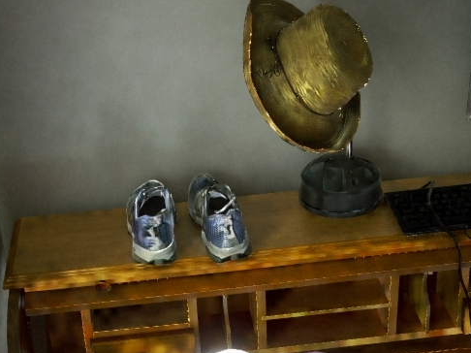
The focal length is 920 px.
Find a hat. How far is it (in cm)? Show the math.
Position in the image: (324, 66)
Edge pixels: (295, 147), (313, 7)
Size in the image = sqrt((313 - 295)**2 + (147 - 7)**2) = 141 px
Physical size ~ 23.6 cm
Distance from the camera = focal length * physical size / size in the image = 920 * 23.6 / 141 = 154.0 cm
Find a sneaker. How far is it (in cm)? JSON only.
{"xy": [230, 240], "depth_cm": 168.0}
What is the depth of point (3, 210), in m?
1.94
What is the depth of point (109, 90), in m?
1.84
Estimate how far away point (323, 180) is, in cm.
187.9
